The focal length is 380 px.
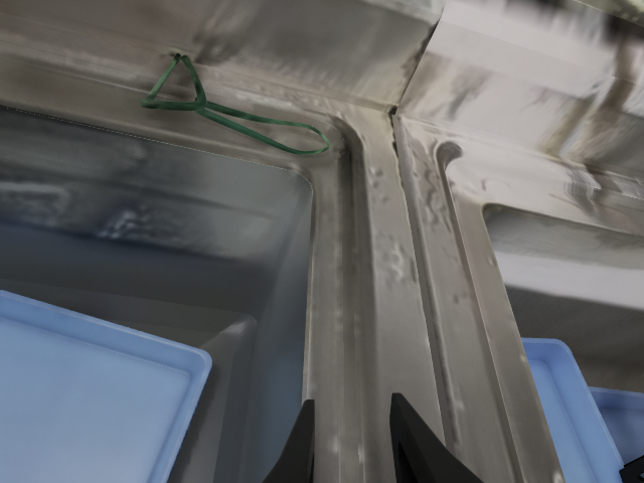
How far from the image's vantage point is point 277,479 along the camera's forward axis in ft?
0.293

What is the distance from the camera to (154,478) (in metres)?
0.353

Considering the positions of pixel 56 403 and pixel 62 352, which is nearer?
pixel 56 403

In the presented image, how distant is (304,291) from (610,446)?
40.7cm

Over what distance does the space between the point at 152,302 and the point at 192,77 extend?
0.278m

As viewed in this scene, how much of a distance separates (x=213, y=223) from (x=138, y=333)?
0.522 ft

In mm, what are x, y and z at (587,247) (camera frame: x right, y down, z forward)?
(266, 6, 384)

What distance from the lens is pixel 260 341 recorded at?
0.430 metres

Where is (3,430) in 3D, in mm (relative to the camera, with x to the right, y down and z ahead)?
(-295, 175, 354)

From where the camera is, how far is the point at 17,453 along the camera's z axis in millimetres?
347

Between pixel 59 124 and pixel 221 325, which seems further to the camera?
pixel 221 325

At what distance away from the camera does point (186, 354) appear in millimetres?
415

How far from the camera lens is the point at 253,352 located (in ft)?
1.512

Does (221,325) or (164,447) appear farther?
(221,325)

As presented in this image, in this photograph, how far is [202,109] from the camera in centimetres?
30.0

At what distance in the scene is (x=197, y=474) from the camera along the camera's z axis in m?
0.391

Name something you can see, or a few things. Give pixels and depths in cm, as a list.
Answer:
- green peeler (197,107): 29.5 cm

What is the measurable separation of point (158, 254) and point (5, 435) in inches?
8.30
